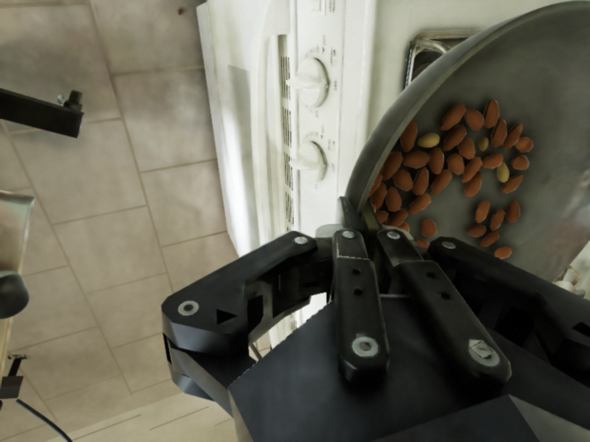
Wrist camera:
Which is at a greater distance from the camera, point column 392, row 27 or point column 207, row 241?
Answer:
point column 207, row 241
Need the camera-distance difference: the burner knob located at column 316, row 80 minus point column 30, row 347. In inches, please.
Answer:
-36.9 in
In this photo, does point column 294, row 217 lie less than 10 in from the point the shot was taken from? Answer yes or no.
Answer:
no
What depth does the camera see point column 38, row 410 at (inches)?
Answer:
56.4 in
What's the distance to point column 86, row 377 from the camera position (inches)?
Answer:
56.9 in
